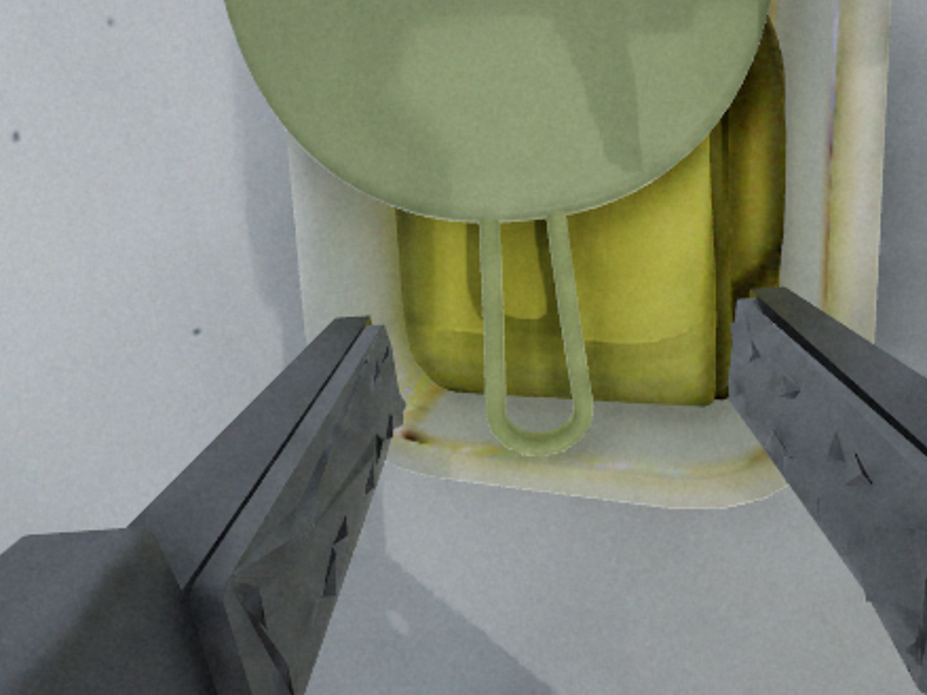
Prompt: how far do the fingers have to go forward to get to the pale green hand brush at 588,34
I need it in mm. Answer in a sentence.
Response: The axial distance from the jaws to the pale green hand brush is 60 millimeters.

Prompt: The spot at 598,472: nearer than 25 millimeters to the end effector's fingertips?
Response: no

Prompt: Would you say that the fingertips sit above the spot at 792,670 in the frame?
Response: Yes.

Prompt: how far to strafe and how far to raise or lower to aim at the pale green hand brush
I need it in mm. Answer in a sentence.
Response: To line the gripper up with the pale green hand brush, it should move 8 millimeters to the right and 43 millimeters up.

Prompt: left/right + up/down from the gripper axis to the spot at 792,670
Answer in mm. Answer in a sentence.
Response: The alignment correction needed for the spot at 792,670 in gripper coordinates is 73 millimeters to the right and 127 millimeters down.

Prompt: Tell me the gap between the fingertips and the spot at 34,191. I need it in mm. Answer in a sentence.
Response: The separation between the fingertips and the spot at 34,191 measures 301 millimeters.

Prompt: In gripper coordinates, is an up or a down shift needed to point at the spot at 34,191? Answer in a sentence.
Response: In the gripper frame, the vertical direction toward the spot at 34,191 is down.

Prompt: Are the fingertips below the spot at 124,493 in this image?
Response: No.

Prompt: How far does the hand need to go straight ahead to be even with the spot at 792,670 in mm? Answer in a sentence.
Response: Only counting the approach direction, the spot at 792,670 is forward of the fingertip plane by 40 millimeters.

